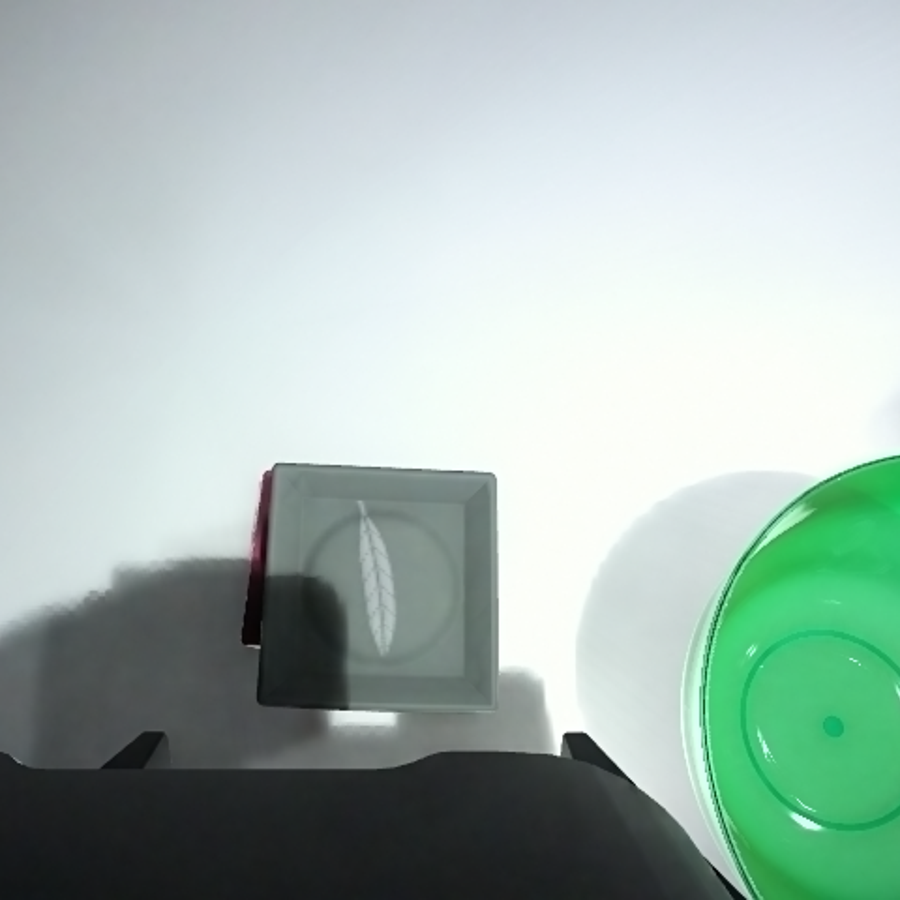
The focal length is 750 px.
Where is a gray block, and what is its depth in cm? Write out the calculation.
Position in the image: (342, 569)
Edges: (376, 712), (387, 467)
Size in the image = sqrt((387 - 376)^2 + (712 - 467)^2) = 245 px
Real size ≈ 5.6 cm
Distance from the camera = focal length * real size / size in the image = 750 * 5.6 / 245 = 17.1 cm
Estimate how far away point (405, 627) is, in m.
0.174
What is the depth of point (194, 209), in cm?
32.7
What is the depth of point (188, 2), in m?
0.360
